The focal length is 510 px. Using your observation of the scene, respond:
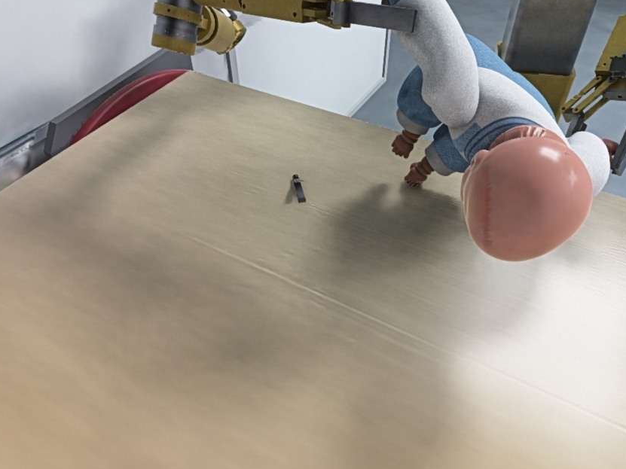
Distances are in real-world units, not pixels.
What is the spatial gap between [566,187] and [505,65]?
0.838ft

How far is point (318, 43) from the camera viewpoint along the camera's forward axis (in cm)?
188.4

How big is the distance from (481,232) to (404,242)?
0.256m

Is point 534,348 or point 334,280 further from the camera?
point 334,280

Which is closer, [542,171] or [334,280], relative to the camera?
[542,171]

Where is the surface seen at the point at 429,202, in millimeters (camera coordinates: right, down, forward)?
(185, -50, 807)

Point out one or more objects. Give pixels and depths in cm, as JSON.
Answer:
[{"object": "baby doll", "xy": [526, 195], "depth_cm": 44.9}]

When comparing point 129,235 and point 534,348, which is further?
point 129,235

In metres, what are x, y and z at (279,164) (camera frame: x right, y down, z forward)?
(-0.059, -0.122, 0.886)

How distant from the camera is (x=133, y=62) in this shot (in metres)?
1.162

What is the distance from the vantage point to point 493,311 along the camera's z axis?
0.654 metres

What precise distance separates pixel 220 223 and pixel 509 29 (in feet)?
2.543

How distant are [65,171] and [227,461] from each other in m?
0.600

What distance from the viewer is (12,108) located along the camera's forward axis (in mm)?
950

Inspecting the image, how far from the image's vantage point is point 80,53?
1.036 meters

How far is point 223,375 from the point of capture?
1.948ft

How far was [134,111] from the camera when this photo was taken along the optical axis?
40.16 inches

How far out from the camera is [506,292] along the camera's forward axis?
67.5 centimetres
